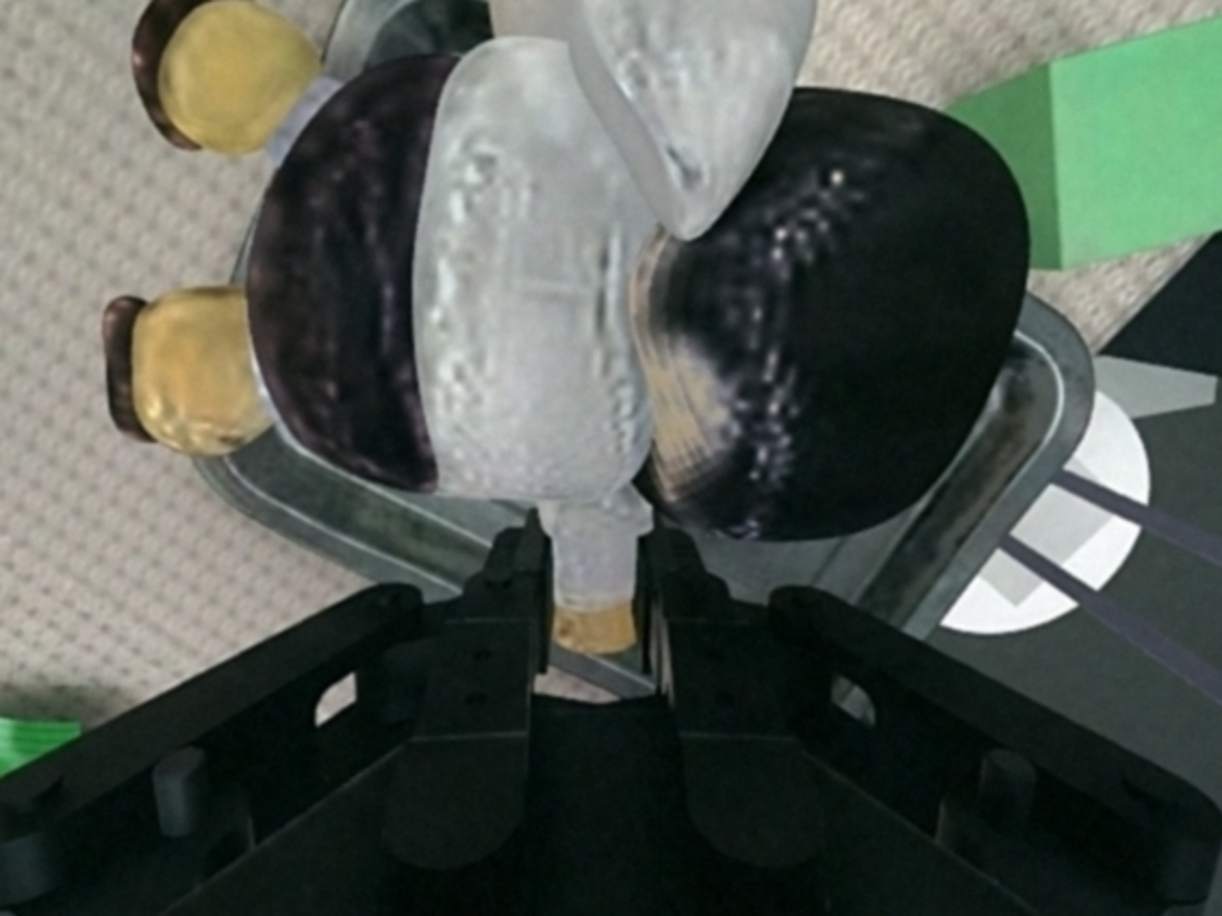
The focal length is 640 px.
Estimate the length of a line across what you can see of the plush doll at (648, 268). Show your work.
Actual span ≈ 16.2 cm
Edge pixels: (138, 23), (974, 426)
Span in pixels = sqrt((974 - 138)^2 + (426 - 23)^2) = 928 px
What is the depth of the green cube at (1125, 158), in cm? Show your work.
Actual span ≈ 5.1 cm
Edge pixels: (1095, 47), (1150, 249)
Span in pixels = sqrt((1150 - 1095)^2 + (249 - 47)^2) = 209 px
Distance = focal length * actual span / span in pixels = 640 * 5.1 / 209 = 15.6 cm
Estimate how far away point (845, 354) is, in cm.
9.2
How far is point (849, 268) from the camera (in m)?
0.090
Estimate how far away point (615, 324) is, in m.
0.101
